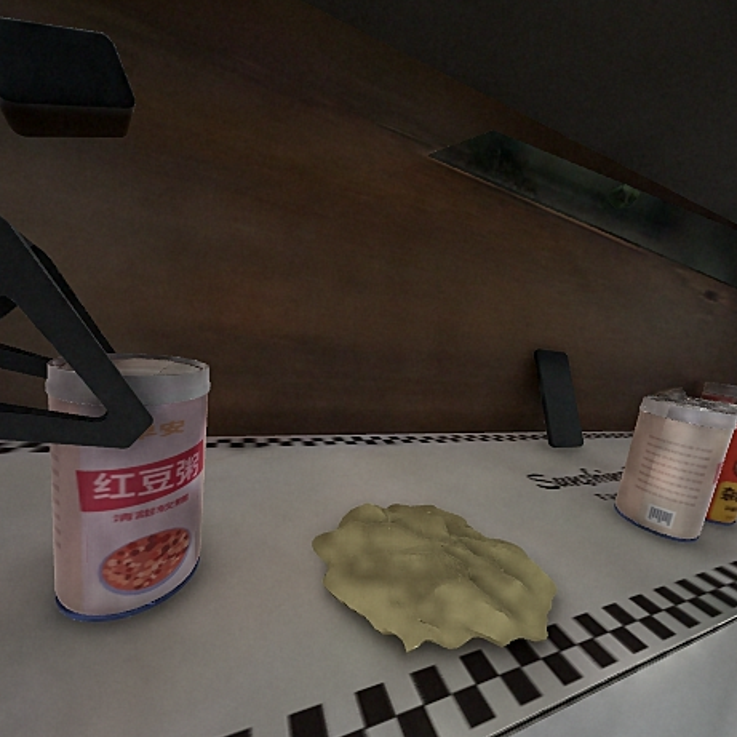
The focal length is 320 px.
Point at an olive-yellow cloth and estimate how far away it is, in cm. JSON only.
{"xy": [416, 598], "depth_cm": 17.7}
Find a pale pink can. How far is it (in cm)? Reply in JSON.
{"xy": [101, 549], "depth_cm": 14.6}
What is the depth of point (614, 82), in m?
0.38
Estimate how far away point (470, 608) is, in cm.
17.4
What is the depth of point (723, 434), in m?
0.27
